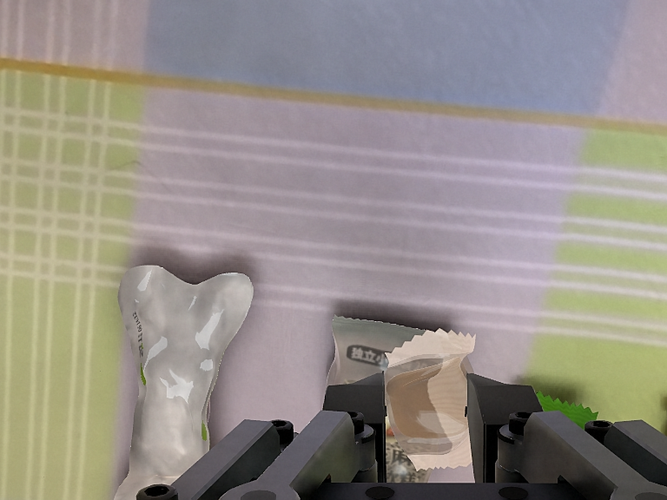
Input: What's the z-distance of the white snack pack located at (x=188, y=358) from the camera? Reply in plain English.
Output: Around 29.3 cm.
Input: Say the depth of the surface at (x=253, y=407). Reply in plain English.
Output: That's 32.1 cm.
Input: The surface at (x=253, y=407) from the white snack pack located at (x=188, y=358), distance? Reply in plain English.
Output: It's about 4.0 cm.
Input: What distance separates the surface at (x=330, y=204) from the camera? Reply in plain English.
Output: I'd estimate 29.1 cm.
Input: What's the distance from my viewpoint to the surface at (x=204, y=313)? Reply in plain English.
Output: Close to 29.0 cm.
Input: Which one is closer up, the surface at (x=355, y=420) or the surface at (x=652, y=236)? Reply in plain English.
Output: It looks like the surface at (x=355, y=420) is nearer.
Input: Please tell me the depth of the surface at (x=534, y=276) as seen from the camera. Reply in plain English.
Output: That's 29.7 cm.
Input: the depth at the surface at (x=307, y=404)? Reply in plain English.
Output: About 31.9 cm.
